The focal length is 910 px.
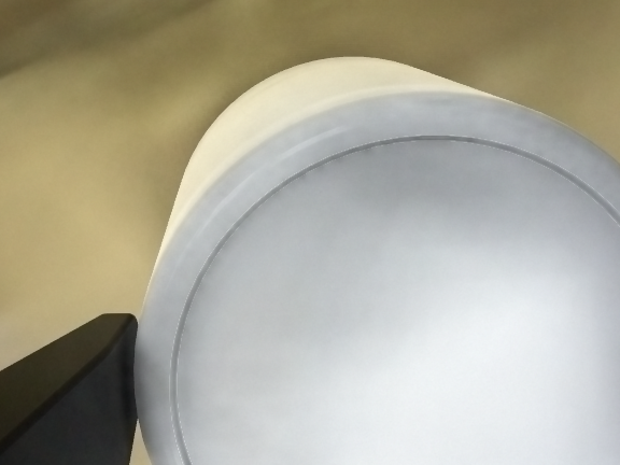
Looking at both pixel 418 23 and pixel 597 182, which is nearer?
pixel 597 182

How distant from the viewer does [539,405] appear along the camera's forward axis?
0.11 meters

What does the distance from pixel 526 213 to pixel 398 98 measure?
0.063 feet

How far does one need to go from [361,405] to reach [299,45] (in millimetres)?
92

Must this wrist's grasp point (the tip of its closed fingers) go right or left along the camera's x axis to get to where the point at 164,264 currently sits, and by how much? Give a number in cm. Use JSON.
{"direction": "left", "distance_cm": 2.9}

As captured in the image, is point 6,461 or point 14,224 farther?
point 14,224

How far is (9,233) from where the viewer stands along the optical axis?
18.1 centimetres

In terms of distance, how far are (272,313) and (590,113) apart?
0.350 feet

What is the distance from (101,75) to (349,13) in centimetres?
5.0

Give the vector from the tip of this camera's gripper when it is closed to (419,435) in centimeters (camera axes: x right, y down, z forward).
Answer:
(0.0, 0.9, -0.7)

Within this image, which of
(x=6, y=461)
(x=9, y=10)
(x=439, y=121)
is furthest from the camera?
(x=9, y=10)

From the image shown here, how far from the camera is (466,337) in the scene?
10.4 cm

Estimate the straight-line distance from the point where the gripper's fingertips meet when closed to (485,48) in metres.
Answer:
0.09

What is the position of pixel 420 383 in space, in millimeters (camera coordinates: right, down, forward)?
(13, 17, 105)

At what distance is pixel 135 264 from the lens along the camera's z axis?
0.605ft

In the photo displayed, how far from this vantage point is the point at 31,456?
0.08 meters

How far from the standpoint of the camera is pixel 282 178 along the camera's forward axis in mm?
98

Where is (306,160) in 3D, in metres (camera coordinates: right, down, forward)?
(0.000, -0.008, 0.098)

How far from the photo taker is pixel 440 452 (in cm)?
10.7

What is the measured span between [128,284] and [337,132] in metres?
0.10

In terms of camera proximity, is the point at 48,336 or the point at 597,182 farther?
the point at 48,336

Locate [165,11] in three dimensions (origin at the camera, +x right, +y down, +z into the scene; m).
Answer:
(-0.028, -0.043, 0.174)

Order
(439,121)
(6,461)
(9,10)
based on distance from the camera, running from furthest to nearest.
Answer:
(9,10), (439,121), (6,461)

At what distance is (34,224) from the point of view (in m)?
0.18

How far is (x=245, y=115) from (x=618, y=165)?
5.7 cm

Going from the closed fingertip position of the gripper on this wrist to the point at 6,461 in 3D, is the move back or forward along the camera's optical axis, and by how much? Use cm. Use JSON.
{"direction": "back", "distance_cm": 3.9}

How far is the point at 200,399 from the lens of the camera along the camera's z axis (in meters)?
0.10
